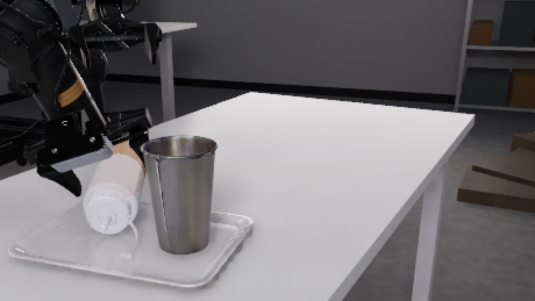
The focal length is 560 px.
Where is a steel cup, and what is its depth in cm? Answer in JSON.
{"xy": [185, 210], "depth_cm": 63.1}
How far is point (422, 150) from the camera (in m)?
1.05
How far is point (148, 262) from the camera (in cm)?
64.2
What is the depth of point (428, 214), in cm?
136.9
